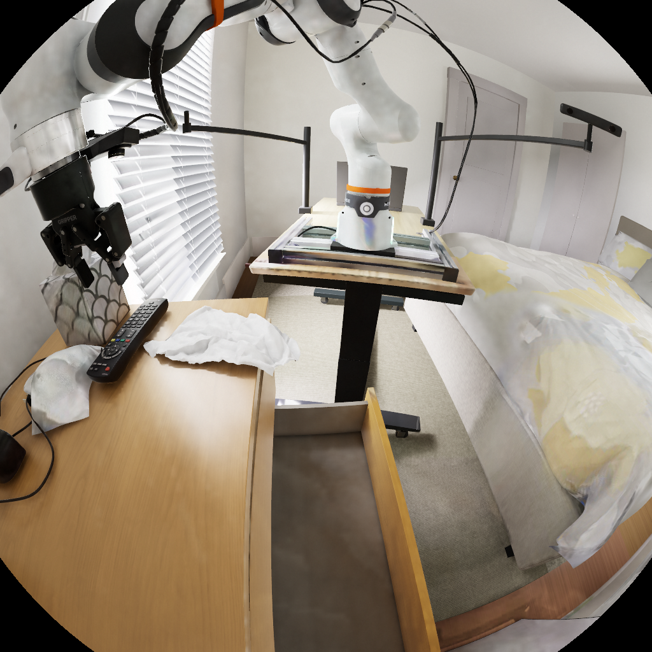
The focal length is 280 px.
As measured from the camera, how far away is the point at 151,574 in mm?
129

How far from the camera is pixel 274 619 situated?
332 millimetres

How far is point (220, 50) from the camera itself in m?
1.03

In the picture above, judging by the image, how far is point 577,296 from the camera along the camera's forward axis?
0.79 meters

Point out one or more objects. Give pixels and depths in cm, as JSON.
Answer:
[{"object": "black remote control", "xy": [121, 348], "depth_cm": 32.5}, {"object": "crumpled white paper towel", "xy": [59, 403], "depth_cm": 22.8}]

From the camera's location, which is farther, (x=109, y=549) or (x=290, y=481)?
(x=290, y=481)

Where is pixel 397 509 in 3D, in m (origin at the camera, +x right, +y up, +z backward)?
(0.138, -0.354, -0.439)

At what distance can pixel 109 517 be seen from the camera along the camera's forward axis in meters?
0.16

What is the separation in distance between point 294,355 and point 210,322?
14.8 cm

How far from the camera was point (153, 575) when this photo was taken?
129 millimetres

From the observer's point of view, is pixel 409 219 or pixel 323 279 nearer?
pixel 323 279

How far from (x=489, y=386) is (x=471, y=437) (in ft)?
0.78

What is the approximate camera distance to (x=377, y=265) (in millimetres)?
691

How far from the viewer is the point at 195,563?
0.489 ft

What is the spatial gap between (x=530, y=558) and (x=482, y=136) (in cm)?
139.3

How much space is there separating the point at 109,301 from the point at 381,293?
2.057 ft

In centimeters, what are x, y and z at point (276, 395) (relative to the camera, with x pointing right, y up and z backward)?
(-23.3, -33.0, -126.2)

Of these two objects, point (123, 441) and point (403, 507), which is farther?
point (403, 507)
